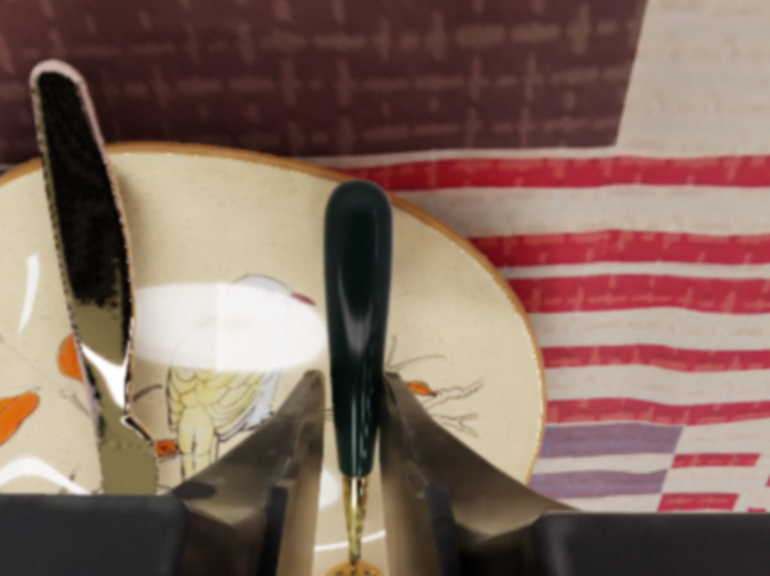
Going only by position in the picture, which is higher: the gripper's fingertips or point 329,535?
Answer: the gripper's fingertips
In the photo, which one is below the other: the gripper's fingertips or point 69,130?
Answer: the gripper's fingertips
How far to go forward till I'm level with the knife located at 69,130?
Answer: ~3.4 centimetres
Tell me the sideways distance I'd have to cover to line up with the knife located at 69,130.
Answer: left 6.6 centimetres
